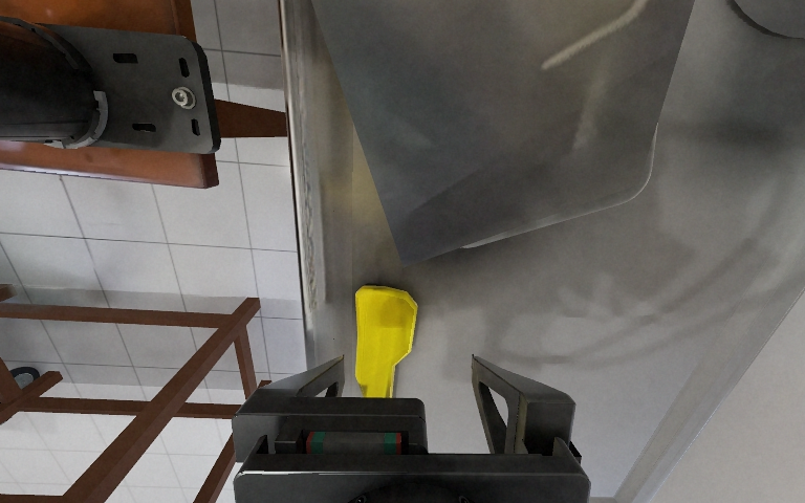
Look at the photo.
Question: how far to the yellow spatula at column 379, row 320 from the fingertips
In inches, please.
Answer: Approximately 1.9 in.

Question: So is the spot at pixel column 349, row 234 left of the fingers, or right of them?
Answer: Should be left.

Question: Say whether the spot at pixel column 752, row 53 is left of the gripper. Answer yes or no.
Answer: No

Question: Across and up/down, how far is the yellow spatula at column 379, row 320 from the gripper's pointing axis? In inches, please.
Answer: The gripper should go 0.8 in to the left and 0.5 in up.

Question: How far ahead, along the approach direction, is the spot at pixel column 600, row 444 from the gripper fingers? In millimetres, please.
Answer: The spot at pixel column 600, row 444: 90 mm.

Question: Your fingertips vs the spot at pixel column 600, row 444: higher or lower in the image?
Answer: The fingertips are higher in the image.

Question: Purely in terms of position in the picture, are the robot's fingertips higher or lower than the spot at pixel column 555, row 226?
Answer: The robot's fingertips are lower in the picture.

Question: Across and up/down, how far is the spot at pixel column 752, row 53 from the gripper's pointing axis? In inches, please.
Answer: The in-plane displacement from the gripper axis to the spot at pixel column 752, row 53 amounts to 7.8 in to the right and 7.5 in up.

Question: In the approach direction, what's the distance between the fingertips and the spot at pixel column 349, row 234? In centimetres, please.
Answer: Around 3.5 cm to go.

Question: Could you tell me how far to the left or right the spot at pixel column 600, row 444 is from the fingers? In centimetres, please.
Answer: Should be 20.7 cm to the right.

